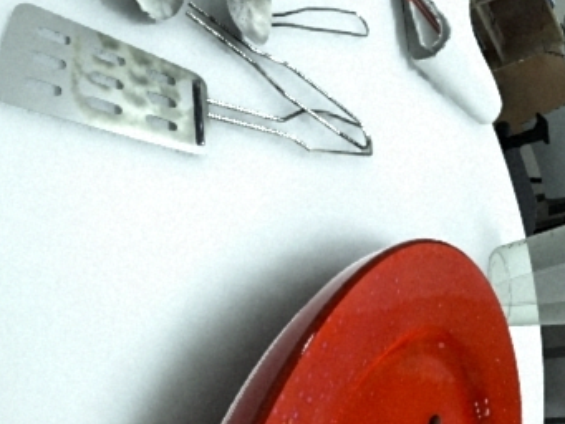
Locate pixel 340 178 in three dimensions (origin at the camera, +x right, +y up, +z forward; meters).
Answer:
(0.026, 0.015, 0.197)

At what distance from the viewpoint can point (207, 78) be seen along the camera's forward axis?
0.150m

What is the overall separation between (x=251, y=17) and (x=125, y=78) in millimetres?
50

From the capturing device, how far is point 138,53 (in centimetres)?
12.7

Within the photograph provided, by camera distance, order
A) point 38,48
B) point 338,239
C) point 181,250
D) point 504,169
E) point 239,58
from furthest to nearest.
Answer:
point 504,169
point 338,239
point 239,58
point 181,250
point 38,48

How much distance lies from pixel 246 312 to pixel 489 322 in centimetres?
15.1

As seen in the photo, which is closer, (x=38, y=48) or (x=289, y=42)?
(x=38, y=48)

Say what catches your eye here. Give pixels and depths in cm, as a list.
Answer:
- white cloth (446,52): 26.9 cm
- red plate (360,338): 13.5 cm
- small steel turner (10,63): 9.7 cm

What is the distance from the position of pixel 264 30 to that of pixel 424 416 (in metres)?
0.179

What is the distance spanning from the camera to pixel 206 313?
133mm

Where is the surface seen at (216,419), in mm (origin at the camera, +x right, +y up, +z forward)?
(-21, -65, 127)

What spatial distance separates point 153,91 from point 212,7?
5.3 centimetres

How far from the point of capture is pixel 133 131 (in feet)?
0.401

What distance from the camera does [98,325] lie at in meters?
0.107

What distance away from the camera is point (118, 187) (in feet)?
0.390

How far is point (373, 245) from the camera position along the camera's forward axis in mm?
207

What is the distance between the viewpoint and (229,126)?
6.06 inches

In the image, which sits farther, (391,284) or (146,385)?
(391,284)
